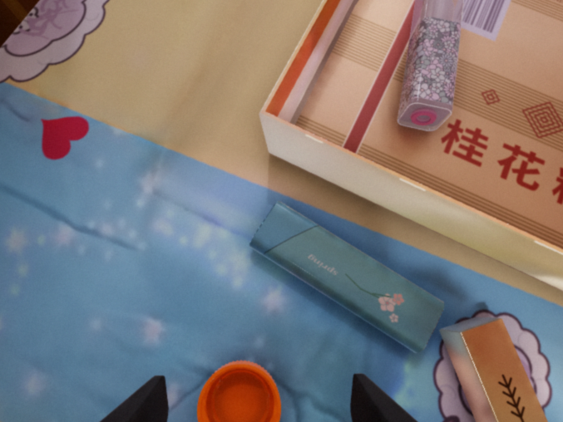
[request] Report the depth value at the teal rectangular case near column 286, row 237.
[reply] Around 14.5cm
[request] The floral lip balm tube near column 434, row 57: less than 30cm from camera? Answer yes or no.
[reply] Yes
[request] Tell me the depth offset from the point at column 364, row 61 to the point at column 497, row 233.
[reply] Around -4.7cm
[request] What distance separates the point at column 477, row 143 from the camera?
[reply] Around 17.0cm
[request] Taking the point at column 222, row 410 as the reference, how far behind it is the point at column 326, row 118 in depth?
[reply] Around 3.6cm
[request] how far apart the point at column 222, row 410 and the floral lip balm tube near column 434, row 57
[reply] Around 17.6cm
